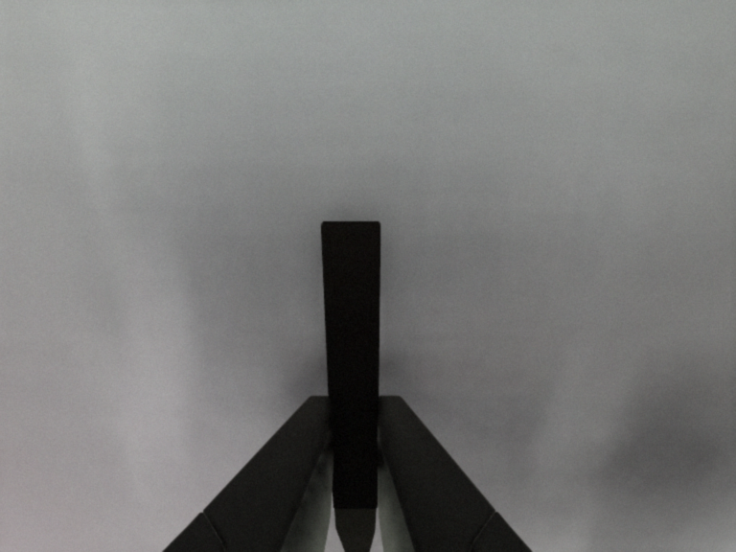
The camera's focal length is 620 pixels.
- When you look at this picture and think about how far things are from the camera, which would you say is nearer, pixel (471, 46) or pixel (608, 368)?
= pixel (471, 46)
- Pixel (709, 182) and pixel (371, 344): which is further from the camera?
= pixel (709, 182)
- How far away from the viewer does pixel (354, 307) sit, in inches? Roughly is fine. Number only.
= 4
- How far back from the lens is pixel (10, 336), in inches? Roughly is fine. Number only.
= 5
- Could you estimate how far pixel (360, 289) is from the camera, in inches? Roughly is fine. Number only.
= 4
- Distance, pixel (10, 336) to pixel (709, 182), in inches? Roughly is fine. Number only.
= 6
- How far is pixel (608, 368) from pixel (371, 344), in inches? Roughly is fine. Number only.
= 3
